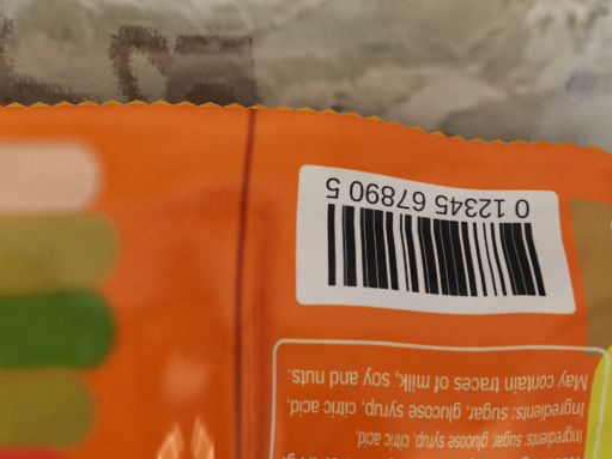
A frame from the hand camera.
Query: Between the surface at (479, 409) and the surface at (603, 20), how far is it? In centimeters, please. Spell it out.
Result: Eight centimetres
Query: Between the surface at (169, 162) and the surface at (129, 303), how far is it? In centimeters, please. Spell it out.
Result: Two centimetres
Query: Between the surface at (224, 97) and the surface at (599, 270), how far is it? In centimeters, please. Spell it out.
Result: Seven centimetres
